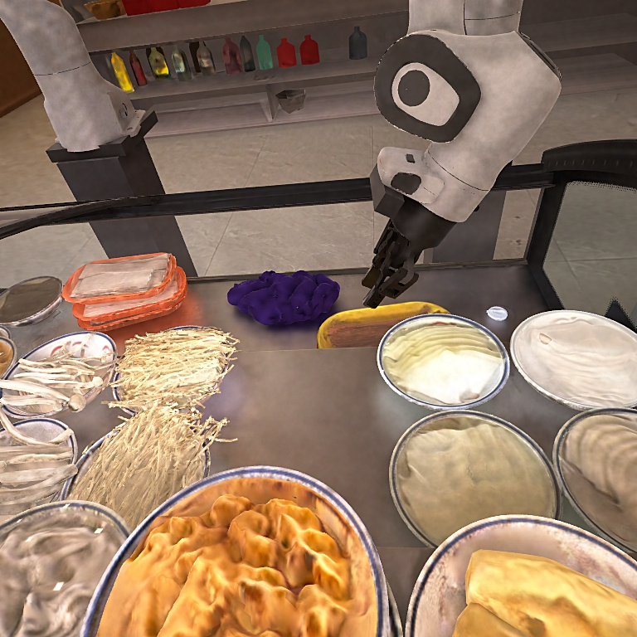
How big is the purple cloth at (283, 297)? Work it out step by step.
Physical size ≈ 20.2 cm
Opposite edges: (227, 297), (338, 297)
Size in the image = 338 - 227 = 111 px
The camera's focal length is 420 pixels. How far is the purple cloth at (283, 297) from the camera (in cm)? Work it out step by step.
Depth = focal length × physical size / size in the image = 420 × 20.2 / 111 = 76.4 cm
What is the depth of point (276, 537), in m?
0.215
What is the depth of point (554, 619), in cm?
19.6
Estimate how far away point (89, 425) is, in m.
0.501
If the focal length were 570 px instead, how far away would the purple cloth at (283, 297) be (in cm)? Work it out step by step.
Depth = focal length × physical size / size in the image = 570 × 20.2 / 111 = 103.7 cm
